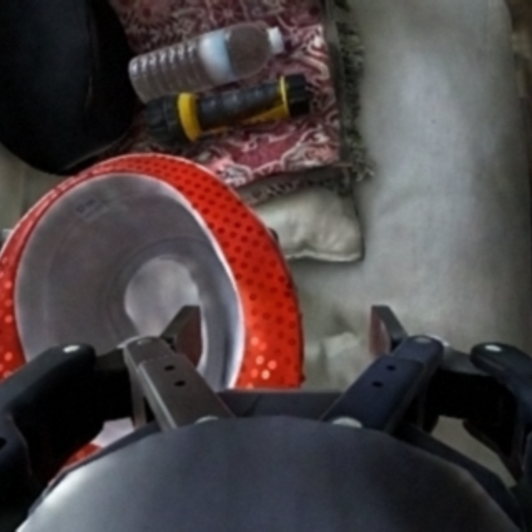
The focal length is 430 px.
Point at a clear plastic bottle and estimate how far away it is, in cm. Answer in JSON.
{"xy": [188, 60], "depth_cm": 52.9}
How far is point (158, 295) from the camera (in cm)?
34.8
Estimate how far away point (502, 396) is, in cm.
12.0
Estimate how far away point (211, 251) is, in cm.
36.1
